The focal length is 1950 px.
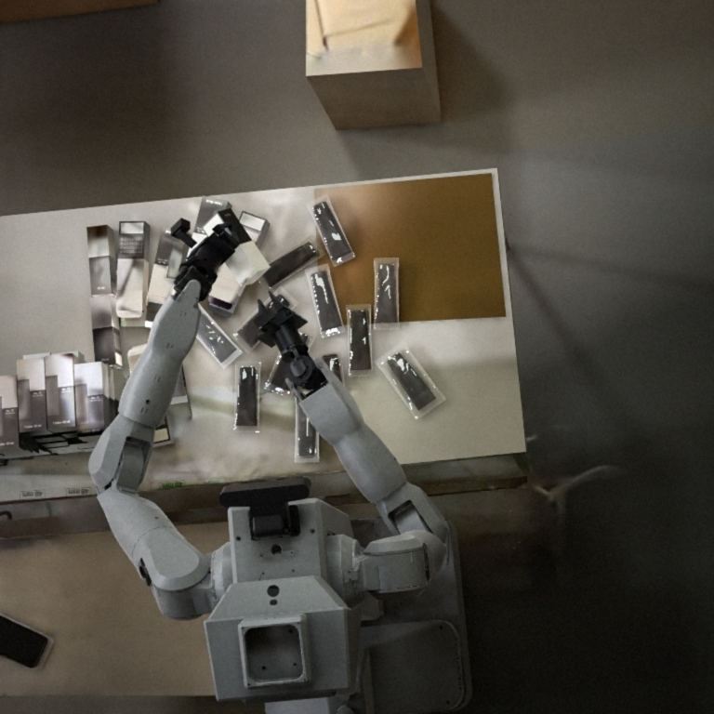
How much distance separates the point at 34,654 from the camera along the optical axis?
15.875ft

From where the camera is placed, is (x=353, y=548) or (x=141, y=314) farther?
(x=141, y=314)

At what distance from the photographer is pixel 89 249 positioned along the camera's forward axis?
4598 mm

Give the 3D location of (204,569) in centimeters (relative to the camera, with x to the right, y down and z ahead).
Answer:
(-30.4, 42.5, 390.3)

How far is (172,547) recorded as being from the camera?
3960 mm

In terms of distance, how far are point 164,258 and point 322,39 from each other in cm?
74.0

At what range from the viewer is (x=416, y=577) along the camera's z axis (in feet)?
12.614

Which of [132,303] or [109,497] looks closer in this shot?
[109,497]

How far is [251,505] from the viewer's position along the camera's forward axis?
147.21 inches

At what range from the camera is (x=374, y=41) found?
4871 mm

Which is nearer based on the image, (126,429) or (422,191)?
(126,429)

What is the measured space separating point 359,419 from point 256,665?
0.735 m

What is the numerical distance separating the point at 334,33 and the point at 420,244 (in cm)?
67.5

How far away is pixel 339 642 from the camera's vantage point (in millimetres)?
3685

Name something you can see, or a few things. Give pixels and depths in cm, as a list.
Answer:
- box [88,418]: 428.9 cm
- brown sheet [398,220]: 456.9 cm
- black flat rectangle [11,635]: 485.5 cm
- clear plastic packet [358,338]: 451.5 cm

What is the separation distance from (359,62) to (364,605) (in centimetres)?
139.8

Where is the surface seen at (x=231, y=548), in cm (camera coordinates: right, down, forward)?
(-24.7, 37.6, 382.6)

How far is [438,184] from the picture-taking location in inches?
179.87
